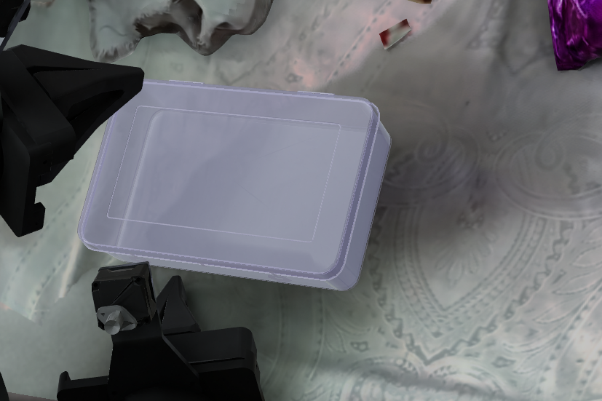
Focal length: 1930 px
Q1. how far away is the translucent plastic box at (206, 195) from the camera in this shot
A1. 103.7 cm

Q2. What's the real length of the translucent plastic box at (206, 195), longest dimension?
A2. 16.1 cm

Q3. The translucent plastic box at (206, 195): how wide?
A3. 10.2 cm

